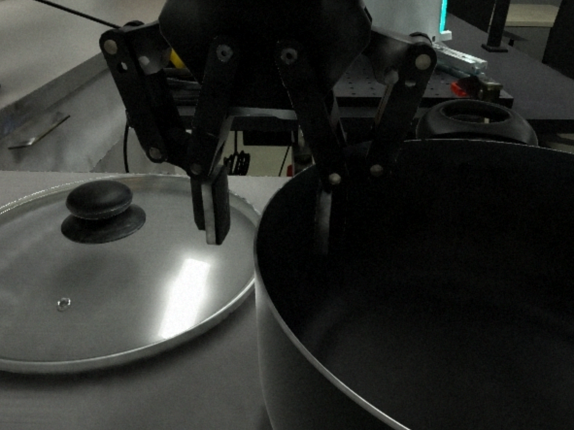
depth at the spot at pixel [379, 43]: 18.6 centimetres
farther target (the spot at pixel [292, 52], the spot at pixel [371, 72]): the spot at pixel [371, 72]
the spot at pixel [292, 52] ↔ the spot at pixel [302, 422] distance: 13.3 centimetres
distance from camera to the spot at pixel [206, 384]: 27.7 centimetres
the spot at pixel [302, 422] range from camera: 17.3 centimetres
the spot at pixel [357, 284] depth (from camera): 34.1 centimetres
Euclidean distance the spot at pixel [60, 115] to the spot at pixel [379, 43]: 85.4 centimetres
